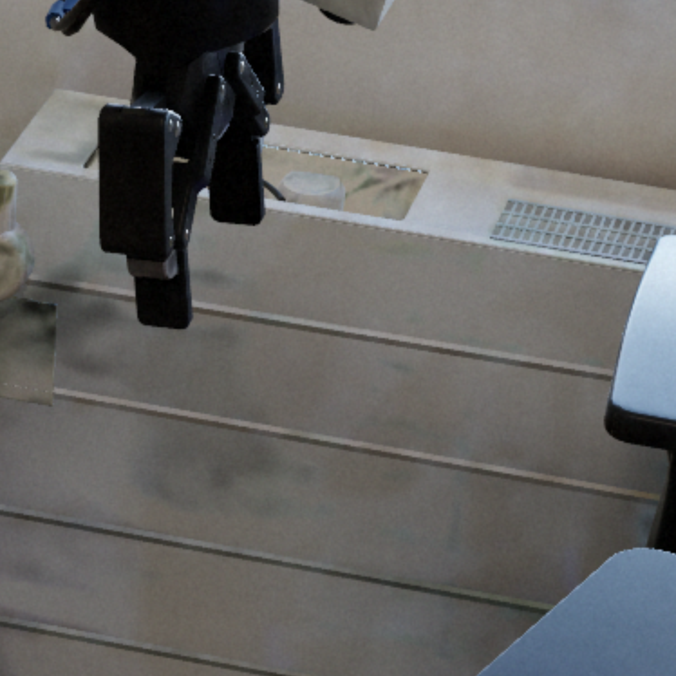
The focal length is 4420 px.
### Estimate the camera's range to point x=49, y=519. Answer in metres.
approx. 2.8 meters

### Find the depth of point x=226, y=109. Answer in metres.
approx. 1.8 meters

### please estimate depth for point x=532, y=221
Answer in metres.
approx. 2.6 meters

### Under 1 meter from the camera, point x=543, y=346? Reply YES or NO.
NO

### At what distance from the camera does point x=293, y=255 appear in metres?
approx. 2.6 meters

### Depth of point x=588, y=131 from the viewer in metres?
approx. 2.7 meters

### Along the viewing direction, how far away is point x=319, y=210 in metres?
approx. 2.6 meters

